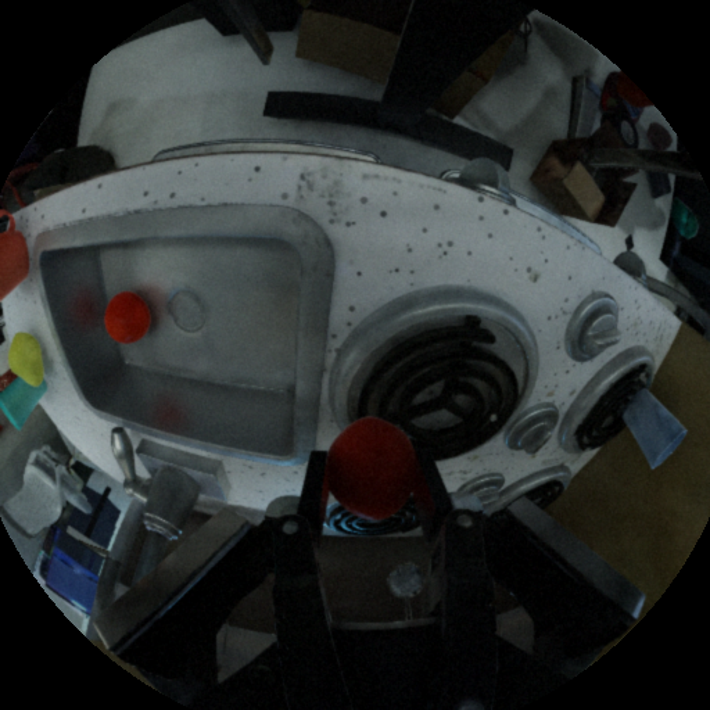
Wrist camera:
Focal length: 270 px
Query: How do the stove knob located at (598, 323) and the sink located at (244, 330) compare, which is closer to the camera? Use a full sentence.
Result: Of the sink located at (244, 330) and the stove knob located at (598, 323), the one nearer the lens is the stove knob.
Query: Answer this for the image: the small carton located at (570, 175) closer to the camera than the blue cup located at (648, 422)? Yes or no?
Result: No.
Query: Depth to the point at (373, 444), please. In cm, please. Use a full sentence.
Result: Relative to the camera, the point at (373, 444) sits at a depth of 9.6 cm.
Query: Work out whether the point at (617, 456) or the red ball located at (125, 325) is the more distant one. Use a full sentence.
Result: Checking the point at (617, 456) against the red ball located at (125, 325), the farther from the camera turns out to be the point at (617, 456).
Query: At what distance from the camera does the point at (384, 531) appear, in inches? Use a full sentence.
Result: From where the picture was taken, the point at (384, 531) is about 9.9 in away.
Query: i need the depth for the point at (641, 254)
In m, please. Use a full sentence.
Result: Looking through the camera, the point at (641, 254) is about 0.576 m away.
